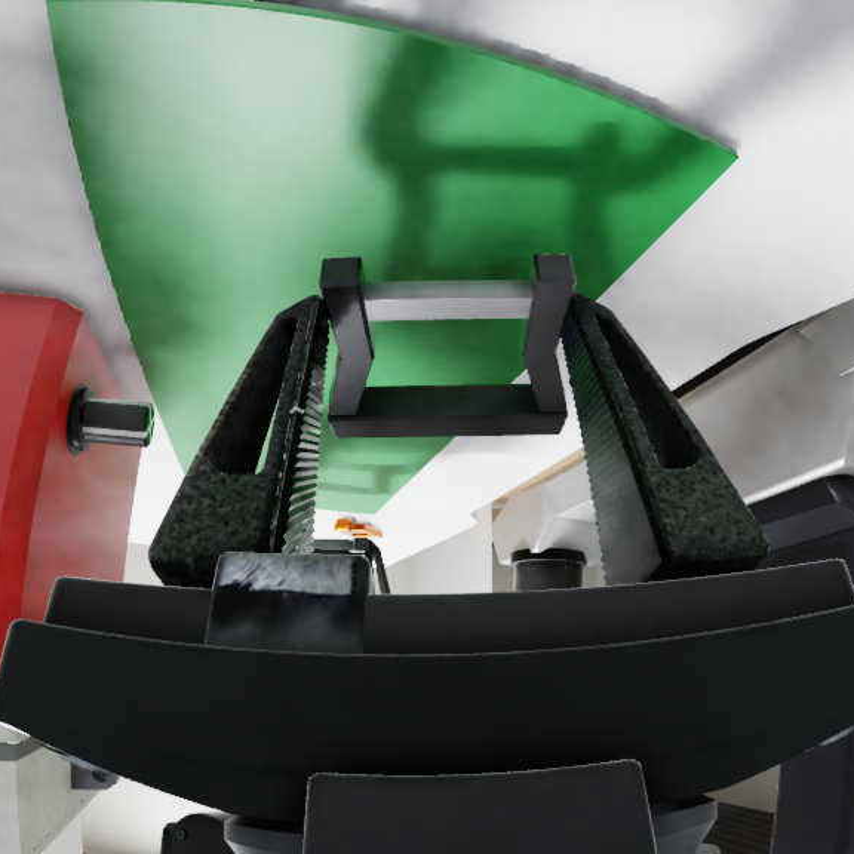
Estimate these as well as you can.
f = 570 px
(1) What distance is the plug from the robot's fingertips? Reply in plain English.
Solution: The straight-line distance between the gripper tips and the plug is 0.133 meters.
